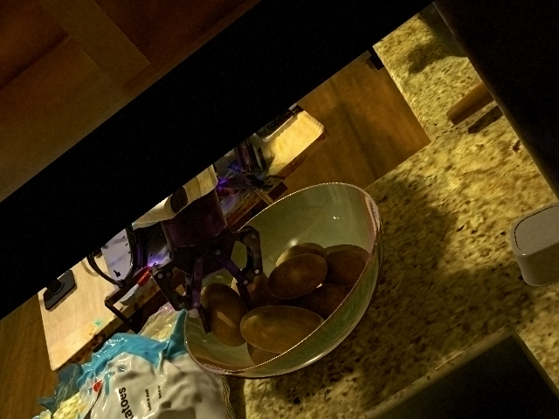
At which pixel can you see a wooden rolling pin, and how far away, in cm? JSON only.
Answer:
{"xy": [474, 104], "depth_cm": 120.8}

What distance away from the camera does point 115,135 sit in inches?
19.48

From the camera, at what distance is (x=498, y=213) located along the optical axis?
107.8 cm

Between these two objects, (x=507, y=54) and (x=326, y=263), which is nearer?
(x=507, y=54)

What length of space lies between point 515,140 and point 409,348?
325 mm

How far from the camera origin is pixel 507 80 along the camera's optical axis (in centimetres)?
69.1

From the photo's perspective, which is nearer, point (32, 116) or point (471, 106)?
point (32, 116)

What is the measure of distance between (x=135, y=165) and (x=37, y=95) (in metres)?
0.230

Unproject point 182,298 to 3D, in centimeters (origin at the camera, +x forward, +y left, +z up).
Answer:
(109.6, 12.0, -10.9)

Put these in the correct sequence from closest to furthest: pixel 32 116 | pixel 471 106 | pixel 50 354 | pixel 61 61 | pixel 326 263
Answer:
pixel 32 116, pixel 61 61, pixel 326 263, pixel 471 106, pixel 50 354

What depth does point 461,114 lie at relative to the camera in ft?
3.982

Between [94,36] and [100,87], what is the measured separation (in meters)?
0.054

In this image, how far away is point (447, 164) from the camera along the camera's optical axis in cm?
121.2

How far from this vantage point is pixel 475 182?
1.147 m

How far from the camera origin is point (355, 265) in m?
1.093

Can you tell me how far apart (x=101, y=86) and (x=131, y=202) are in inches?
4.93

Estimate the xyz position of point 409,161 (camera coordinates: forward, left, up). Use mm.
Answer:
(1275, -185, 69)

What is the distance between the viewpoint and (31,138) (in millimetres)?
628

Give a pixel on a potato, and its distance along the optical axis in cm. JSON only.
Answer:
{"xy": [313, 271], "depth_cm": 109.0}
